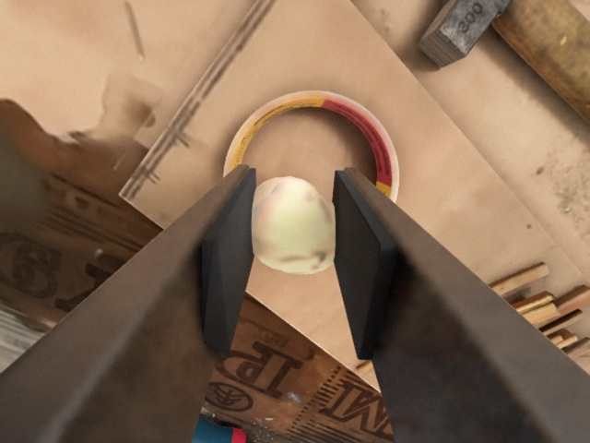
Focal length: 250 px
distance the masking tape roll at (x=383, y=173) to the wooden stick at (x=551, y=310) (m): 0.14
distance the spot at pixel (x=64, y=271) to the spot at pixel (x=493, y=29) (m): 0.31
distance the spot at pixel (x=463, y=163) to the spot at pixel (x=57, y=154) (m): 0.25
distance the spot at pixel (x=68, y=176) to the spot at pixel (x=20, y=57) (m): 0.07
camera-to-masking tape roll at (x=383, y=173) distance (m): 0.13
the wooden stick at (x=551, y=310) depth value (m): 0.16
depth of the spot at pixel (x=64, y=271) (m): 0.18
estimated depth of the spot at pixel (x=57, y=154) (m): 0.16
